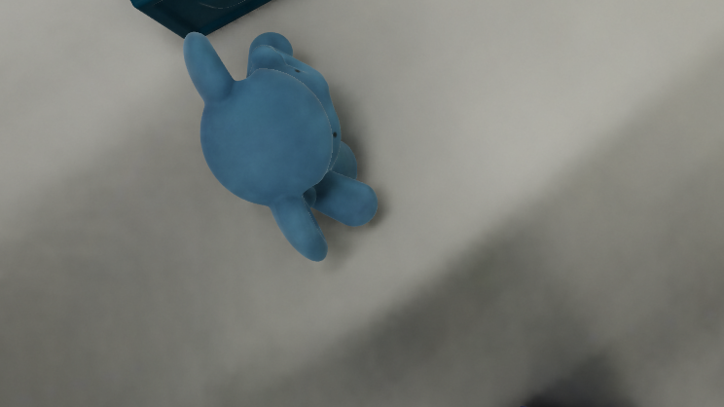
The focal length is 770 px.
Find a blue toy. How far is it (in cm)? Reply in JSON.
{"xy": [258, 137], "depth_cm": 21.4}
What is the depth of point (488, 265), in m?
0.298
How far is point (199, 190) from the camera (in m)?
0.301
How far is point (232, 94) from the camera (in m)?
0.217
